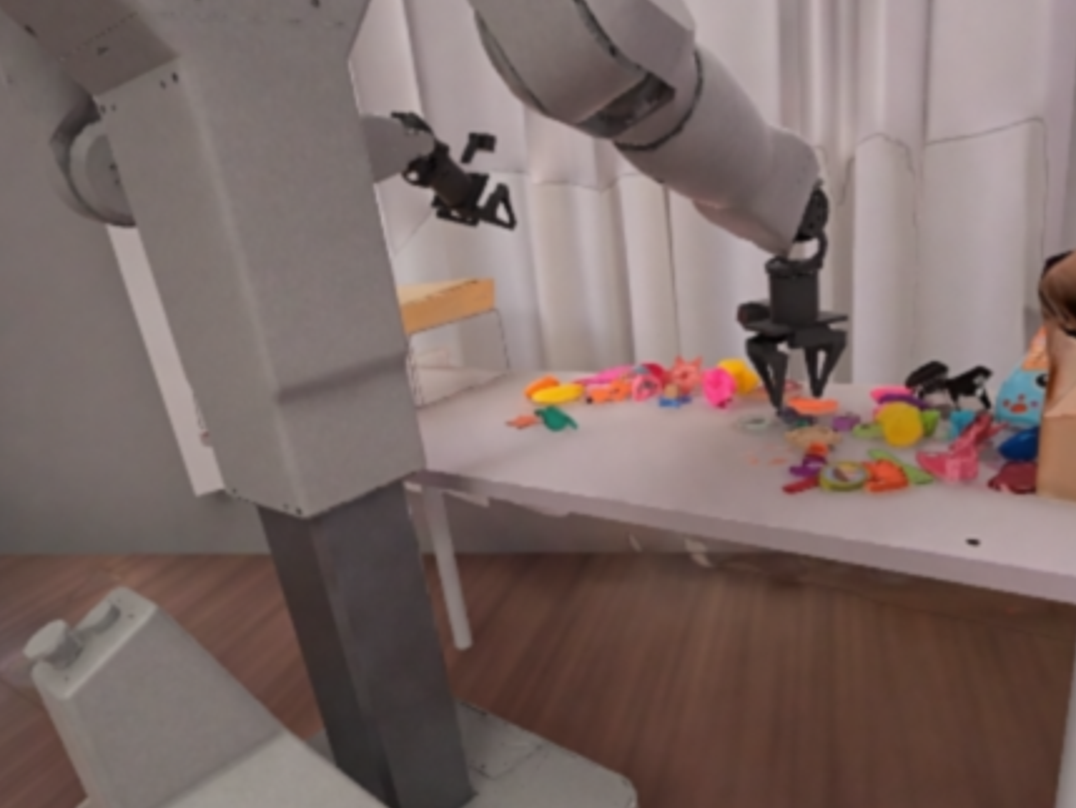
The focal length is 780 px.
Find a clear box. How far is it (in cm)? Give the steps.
Pixel: (452, 350)
Opposite edges: (447, 323), (467, 388)
Apparent size = √((467 − 447)² + (388 − 323)²) = 68 px
Real size ≈ 11.8 cm
Depth = focal length × real size ÷ apparent size = 780 × 11.8 ÷ 68 = 135.4 cm
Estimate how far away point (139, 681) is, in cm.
68.9
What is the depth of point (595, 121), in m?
0.60
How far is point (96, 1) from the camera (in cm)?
57.8
